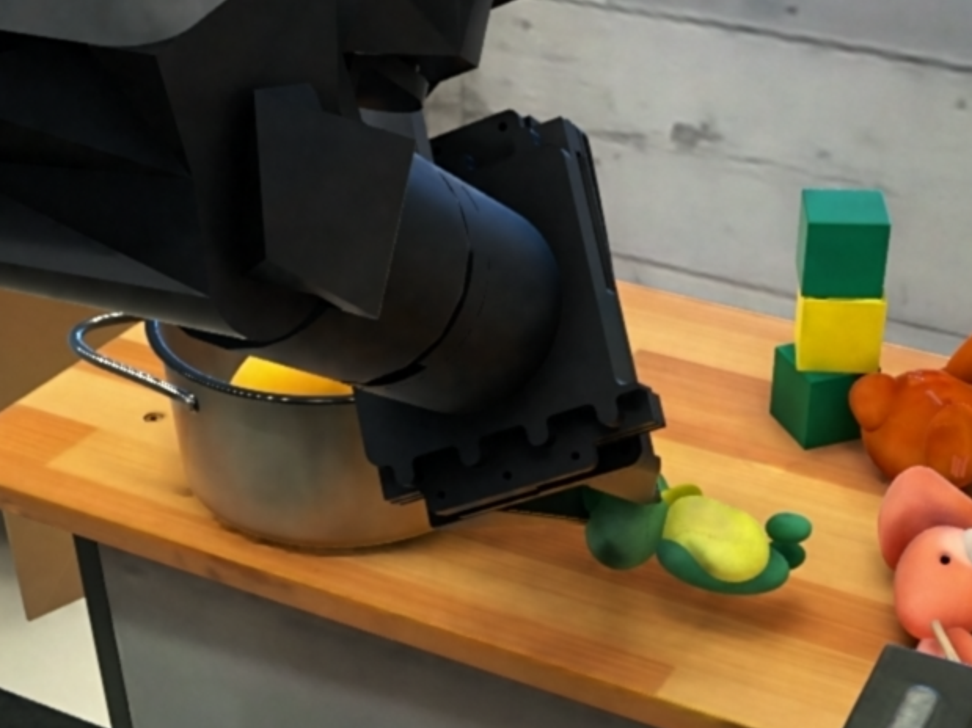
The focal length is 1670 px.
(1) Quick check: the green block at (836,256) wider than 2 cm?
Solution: Yes
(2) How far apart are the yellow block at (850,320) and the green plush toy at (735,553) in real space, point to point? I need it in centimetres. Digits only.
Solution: 13
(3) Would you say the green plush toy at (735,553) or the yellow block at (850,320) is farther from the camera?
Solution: yellow block
